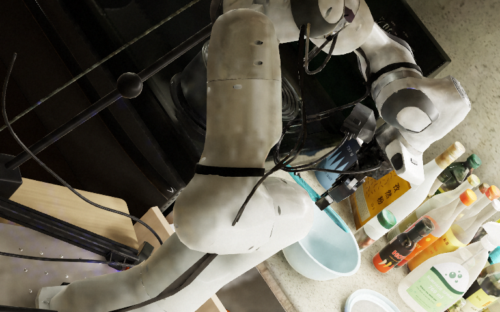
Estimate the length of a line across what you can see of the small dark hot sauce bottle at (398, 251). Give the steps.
Real span ~ 4.6 cm
Endpoints: (390, 241), (404, 258)
Apparent span = sqrt((404 - 390)**2 + (258 - 241)**2) = 22 px
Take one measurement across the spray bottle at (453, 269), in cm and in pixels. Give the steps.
Real span ~ 21.1 cm
Endpoints: (408, 306), (483, 246)
Apparent span = sqrt((483 - 408)**2 + (306 - 246)**2) = 96 px
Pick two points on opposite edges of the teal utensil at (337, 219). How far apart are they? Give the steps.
Real span ~ 6.6 cm
Endpoints: (325, 208), (349, 231)
Apparent span = sqrt((349 - 325)**2 + (231 - 208)**2) = 33 px
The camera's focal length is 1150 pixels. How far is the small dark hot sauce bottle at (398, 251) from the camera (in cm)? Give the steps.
Depth = focal length * real span / apparent span = 1150 * 4.6 / 22 = 240.5 cm
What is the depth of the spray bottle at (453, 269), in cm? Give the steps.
Depth = focal length * real span / apparent span = 1150 * 21.1 / 96 = 252.8 cm
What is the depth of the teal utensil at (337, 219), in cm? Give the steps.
Depth = focal length * real span / apparent span = 1150 * 6.6 / 33 = 230.0 cm
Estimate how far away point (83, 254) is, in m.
1.96
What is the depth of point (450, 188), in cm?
256.0
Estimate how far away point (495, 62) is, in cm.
253.9
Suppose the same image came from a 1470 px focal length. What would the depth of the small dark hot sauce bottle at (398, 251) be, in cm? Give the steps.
Depth = focal length * real span / apparent span = 1470 * 4.6 / 22 = 307.4 cm
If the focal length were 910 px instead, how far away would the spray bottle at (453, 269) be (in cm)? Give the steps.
Depth = focal length * real span / apparent span = 910 * 21.1 / 96 = 200.0 cm
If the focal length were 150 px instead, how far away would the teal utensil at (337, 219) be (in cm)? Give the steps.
Depth = focal length * real span / apparent span = 150 * 6.6 / 33 = 30.0 cm
